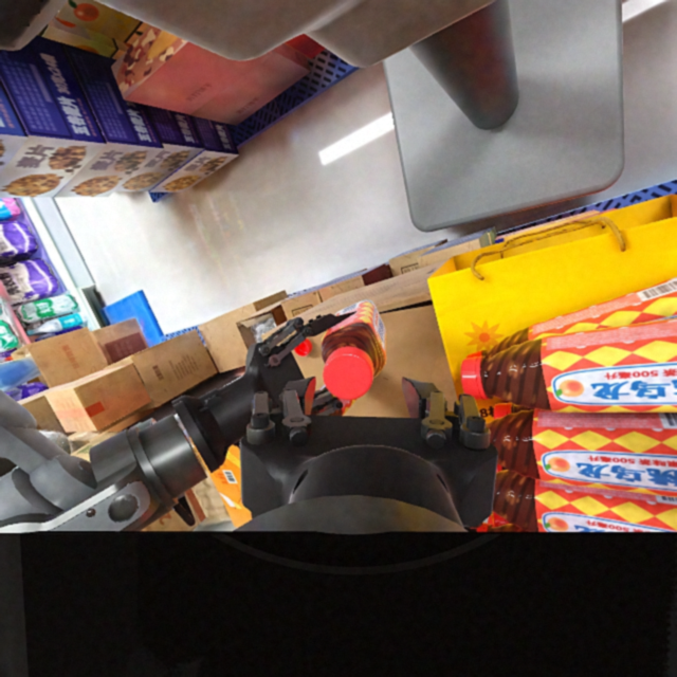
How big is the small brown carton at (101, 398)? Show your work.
Physical size ~ 36.2 cm
Edges: (57, 417), (141, 382)
Size in pixels = sqrt((141 - 57)**2 + (417 - 382)**2) = 91 px
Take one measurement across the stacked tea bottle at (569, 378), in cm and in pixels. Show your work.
Physical size ~ 6.5 cm
Edges: (569, 332), (569, 412)
Size in pixels = 412 - 332 = 80 px
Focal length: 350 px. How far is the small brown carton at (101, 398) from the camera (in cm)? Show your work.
Depth = focal length * physical size / size in pixels = 350 * 36.2 / 91 = 139.2 cm
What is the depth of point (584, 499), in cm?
29.9
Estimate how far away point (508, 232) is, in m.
1.244
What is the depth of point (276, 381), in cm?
32.2
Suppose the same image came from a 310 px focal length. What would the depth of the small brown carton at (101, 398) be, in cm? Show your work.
Depth = focal length * physical size / size in pixels = 310 * 36.2 / 91 = 123.3 cm
